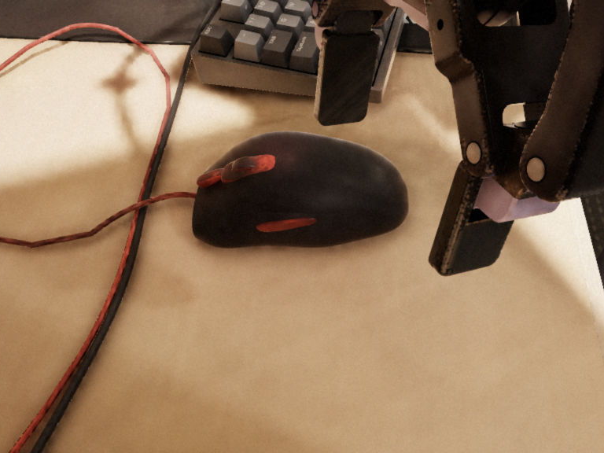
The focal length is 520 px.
depth from camera for the computer mouse at x=326, y=196
A rough figure will do.
26 cm
Report the point-to-point distance between the computer mouse at x=326, y=196 and the red cable at x=123, y=212. A rough figure will do.
12 cm
Guess how far the surface at x=538, y=141 is from the lens. A rough figure will do.
10 cm
Give the depth of the surface at x=42, y=24 relative to the camera. A rough figure will do.
45 cm
For the log: distance between the black cable at x=118, y=300 and the surface at x=141, y=246? A rough figure will do.
4 cm
